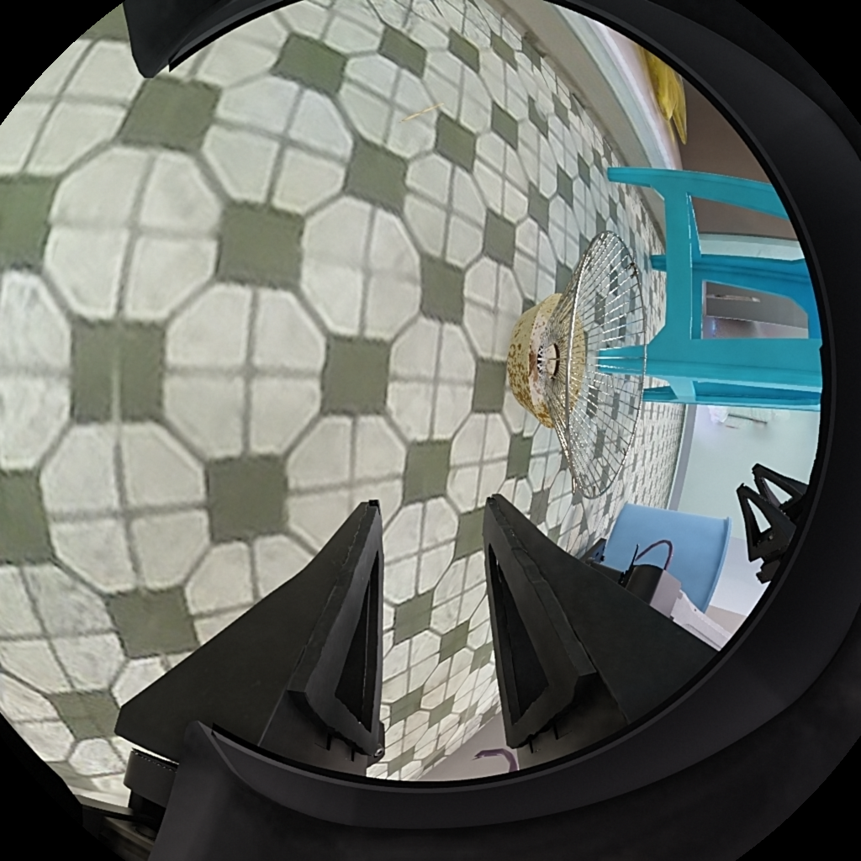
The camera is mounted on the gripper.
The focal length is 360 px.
- Euclidean distance to the wire fan guard @ (552,338) from fingertips: 23.5 cm
- pixel (648,351) sideways distance from gripper: 29.5 cm right
- approach-axis distance from the gripper tips to pixel (678,367): 28.4 cm
- forward reach from the jaw tips to pixel (690,367): 27.5 cm
- pixel (648,351) distance along gripper axis: 31.9 cm
- left/right shift for pixel (690,367): 33.7 cm right
